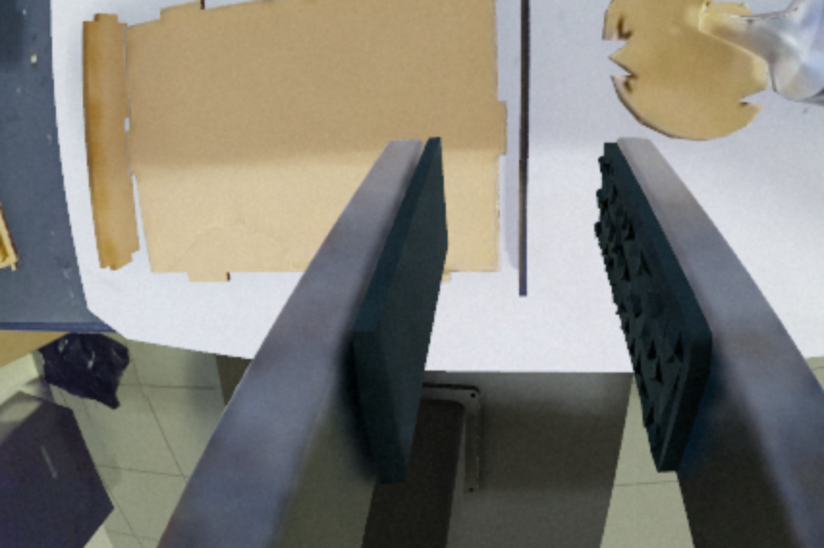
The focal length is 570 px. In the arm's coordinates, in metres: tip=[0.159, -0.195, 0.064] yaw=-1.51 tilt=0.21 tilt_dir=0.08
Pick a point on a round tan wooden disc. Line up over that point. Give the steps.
Round tan wooden disc: pixel (664, 83)
Spot straight below the gripper: (517, 147)
Gap right in the image: about 0.041 m
Gap up in the image: about 0.019 m
Image right, in the arm's axes = (cos(yaw), sin(yaw)) = (cos(-1.51), sin(-1.51)) = (0.061, -0.998)
Image up, in the arm's axes = (-sin(yaw), cos(yaw)) = (0.998, 0.061)
Move = gap right * image right + gap up * image up = 0.041 * (0.061, -0.998) + 0.019 * (0.998, 0.061) = (0.021, -0.040) m
Target = tip + move = (0.159, -0.195) + (0.021, -0.040) = (0.180, -0.235) m
Distance to move = sqrt(0.021^2 + (-0.040)^2) = 0.045 m
Lined up already (within 0.02 m)? 0.045 >= 0.02, so no
